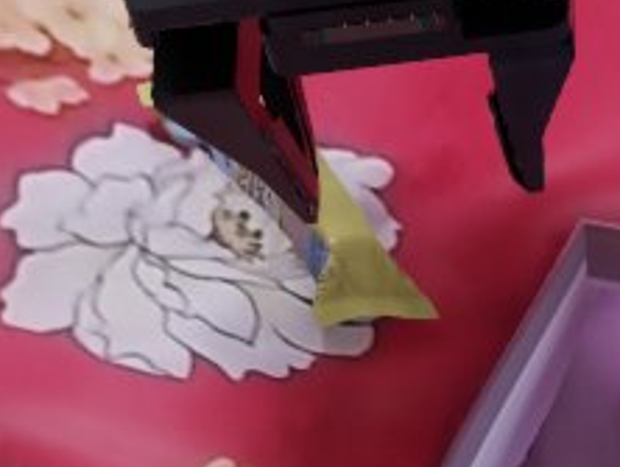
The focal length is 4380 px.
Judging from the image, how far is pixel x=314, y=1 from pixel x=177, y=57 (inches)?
1.8 inches
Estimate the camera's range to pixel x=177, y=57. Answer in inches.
40.7 inches
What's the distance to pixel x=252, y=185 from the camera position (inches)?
45.8 inches
